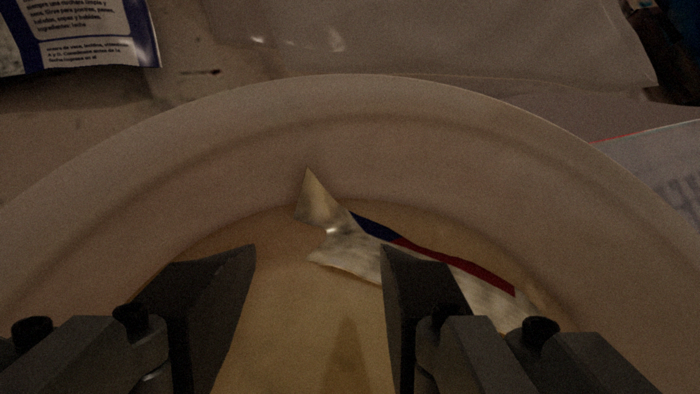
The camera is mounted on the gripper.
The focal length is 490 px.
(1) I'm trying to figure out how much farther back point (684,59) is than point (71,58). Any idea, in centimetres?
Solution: The distance from the camera to point (684,59) exceeds that to point (71,58) by 14.5 cm.
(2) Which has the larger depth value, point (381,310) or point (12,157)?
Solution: In terms of distance to the camera, between point (381,310) and point (12,157) the larger belongs to point (12,157).
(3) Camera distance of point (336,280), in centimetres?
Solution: Point (336,280) sits 16.2 cm from the camera.
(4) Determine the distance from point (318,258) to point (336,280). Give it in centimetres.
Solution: distance from point (318,258) to point (336,280) is roughly 1.0 cm
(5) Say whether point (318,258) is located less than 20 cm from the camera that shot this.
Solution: yes
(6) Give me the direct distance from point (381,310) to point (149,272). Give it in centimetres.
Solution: A straight line from point (381,310) to point (149,272) would be 7.4 cm long.
